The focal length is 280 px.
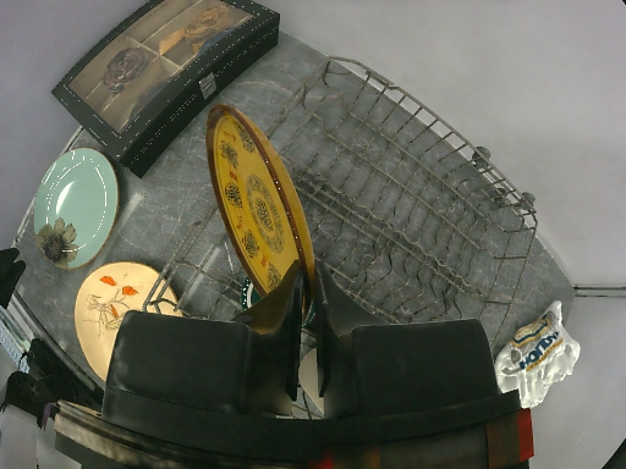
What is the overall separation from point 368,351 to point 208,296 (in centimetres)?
37.4

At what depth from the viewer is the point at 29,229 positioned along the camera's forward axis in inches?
12.57

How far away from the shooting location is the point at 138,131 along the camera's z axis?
0.299 m

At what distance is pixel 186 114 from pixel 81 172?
0.689 feet

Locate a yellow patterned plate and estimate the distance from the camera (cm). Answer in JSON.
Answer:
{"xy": [253, 191], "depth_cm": 18.6}

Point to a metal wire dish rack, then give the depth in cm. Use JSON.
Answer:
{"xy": [483, 161], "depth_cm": 36.8}

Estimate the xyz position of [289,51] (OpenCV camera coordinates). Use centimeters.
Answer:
(-4.3, -33.2, 43.1)

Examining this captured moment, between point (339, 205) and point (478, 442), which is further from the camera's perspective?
point (339, 205)

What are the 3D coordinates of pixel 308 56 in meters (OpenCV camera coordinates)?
(-0.008, -0.323, 0.435)

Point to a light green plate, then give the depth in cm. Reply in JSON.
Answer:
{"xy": [84, 211], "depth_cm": 33.8}

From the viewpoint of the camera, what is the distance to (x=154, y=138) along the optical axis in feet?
1.095

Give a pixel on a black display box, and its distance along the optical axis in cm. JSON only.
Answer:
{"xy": [169, 73], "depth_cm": 31.8}

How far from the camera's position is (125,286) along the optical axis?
33.6cm

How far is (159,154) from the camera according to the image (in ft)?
1.219

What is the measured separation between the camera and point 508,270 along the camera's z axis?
17.78 inches

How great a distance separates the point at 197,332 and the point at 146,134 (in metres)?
0.375

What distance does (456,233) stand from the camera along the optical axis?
43.9cm

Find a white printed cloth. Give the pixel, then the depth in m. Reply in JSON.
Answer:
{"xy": [539, 353], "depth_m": 0.364}

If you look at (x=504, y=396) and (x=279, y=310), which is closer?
(x=504, y=396)

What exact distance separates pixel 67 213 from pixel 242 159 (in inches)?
15.16

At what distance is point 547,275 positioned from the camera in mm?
473

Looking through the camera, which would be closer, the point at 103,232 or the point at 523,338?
the point at 103,232
